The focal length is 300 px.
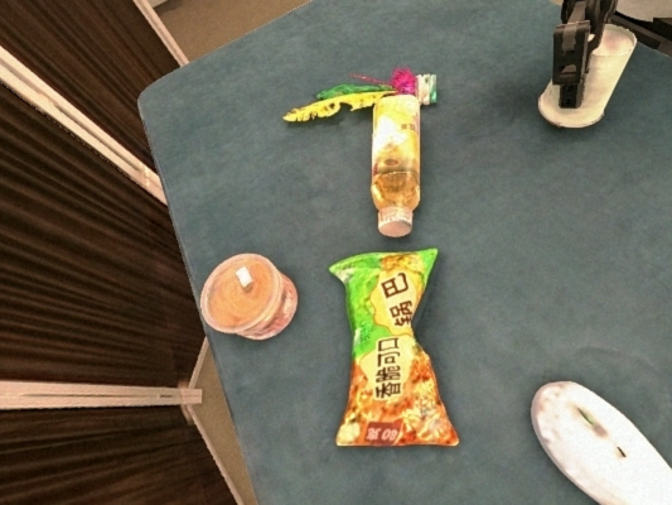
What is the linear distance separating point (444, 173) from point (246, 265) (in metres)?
0.272

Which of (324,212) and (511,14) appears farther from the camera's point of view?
(511,14)

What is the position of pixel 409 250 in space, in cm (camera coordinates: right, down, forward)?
(8.9, -0.2, 35.1)

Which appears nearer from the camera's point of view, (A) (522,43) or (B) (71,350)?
(A) (522,43)

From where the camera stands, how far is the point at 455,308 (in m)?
0.309

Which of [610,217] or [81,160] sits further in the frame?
[81,160]

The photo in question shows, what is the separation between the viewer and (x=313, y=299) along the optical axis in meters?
0.355

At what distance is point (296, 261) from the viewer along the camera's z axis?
1.255 ft

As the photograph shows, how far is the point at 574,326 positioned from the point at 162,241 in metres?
1.015

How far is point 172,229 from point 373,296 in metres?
0.881

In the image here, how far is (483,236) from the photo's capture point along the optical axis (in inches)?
13.17

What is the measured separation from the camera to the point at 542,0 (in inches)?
19.09

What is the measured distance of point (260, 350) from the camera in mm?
345

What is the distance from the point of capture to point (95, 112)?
0.769 metres

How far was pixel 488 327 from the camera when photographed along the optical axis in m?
0.293

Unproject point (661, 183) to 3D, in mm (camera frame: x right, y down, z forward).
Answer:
(369, -78, 308)

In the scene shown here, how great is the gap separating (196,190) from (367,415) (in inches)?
15.93
